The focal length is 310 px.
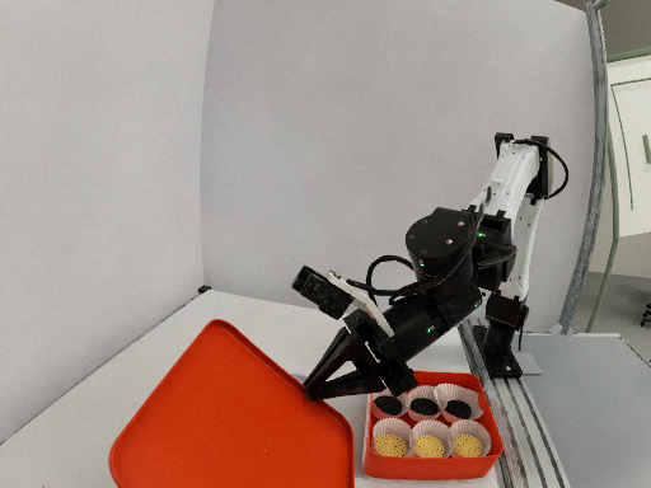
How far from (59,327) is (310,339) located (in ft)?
1.70

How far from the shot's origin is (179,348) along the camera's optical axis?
568 millimetres

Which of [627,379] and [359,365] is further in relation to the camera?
[627,379]

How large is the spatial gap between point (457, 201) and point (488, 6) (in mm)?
531

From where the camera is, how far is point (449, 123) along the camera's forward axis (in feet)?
2.14

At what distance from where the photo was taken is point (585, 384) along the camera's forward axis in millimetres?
468

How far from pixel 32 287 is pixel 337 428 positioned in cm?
50.8

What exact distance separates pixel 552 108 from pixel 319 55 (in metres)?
0.61

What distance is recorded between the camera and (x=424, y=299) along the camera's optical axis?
287 millimetres

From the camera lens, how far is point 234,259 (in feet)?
2.83

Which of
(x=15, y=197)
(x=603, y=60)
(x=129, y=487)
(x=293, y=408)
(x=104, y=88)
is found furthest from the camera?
(x=603, y=60)

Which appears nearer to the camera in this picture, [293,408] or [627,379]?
[293,408]

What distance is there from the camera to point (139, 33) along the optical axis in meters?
0.46

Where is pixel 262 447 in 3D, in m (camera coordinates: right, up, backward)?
(-0.049, -0.157, -0.199)

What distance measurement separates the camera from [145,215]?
61.8 centimetres

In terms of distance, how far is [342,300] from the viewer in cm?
27.4

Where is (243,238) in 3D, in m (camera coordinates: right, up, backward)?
(-0.228, 0.016, -0.838)
